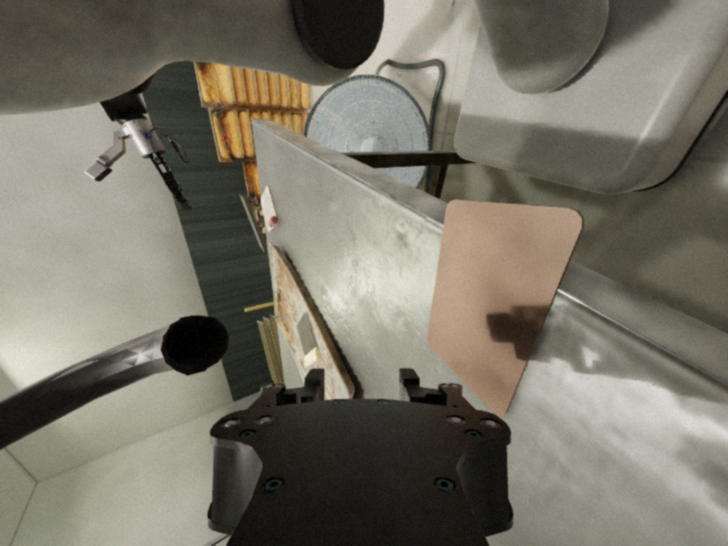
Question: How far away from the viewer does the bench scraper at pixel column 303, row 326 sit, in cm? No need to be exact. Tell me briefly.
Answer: 67 centimetres from the camera.

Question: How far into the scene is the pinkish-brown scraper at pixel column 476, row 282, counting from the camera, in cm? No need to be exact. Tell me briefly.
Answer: 19 centimetres from the camera.

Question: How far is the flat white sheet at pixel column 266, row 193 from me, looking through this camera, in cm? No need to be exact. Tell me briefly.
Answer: Estimated at 71 centimetres.

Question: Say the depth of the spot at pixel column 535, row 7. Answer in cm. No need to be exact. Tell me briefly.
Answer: The camera is 41 centimetres from the spot at pixel column 535, row 7.

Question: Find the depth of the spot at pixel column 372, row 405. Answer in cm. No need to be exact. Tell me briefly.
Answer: Its depth is about 10 centimetres.

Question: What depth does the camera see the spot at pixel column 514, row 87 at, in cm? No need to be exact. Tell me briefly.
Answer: It's 56 centimetres away.

